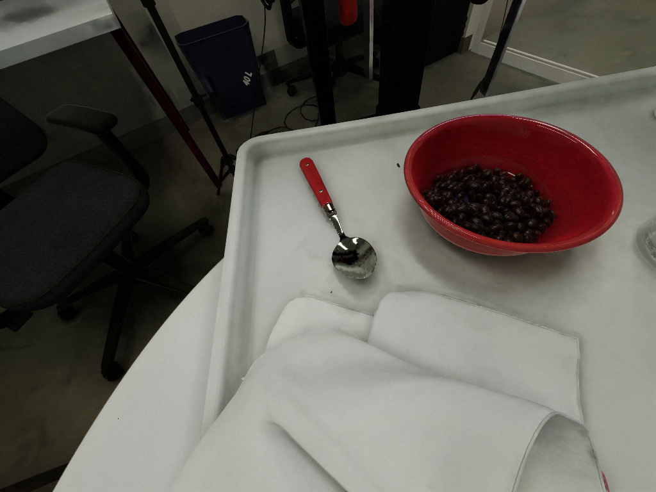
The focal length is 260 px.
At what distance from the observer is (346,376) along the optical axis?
0.144 metres

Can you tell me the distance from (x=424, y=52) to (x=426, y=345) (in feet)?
1.587

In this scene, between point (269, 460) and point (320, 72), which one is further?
point (320, 72)

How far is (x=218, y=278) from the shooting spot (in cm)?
26.7

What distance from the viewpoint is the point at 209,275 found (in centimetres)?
27.1

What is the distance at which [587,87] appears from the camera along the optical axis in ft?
1.029

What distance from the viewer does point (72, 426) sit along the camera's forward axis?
0.878 metres

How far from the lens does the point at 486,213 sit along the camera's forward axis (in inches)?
9.18

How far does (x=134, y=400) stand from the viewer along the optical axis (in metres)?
0.215

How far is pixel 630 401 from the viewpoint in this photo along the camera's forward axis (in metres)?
0.170

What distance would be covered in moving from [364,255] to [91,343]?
131.0 cm

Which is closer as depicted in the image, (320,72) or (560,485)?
(560,485)

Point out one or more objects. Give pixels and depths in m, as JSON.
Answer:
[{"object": "tripod", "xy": [198, 98], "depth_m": 0.918}, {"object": "office chair", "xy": [76, 213], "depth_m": 0.755}, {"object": "red handled spoon", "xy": [345, 256], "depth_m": 0.252}, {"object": "red bowl", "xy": [554, 163], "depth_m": 0.244}]

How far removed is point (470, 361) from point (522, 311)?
7.3 cm

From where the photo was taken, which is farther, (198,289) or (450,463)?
(198,289)

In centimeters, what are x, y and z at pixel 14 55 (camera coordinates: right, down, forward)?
(-88.4, -53.7, 72.9)

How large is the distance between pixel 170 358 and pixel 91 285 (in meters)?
1.126

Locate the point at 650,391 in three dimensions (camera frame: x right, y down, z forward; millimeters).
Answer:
(214, 97, 172)
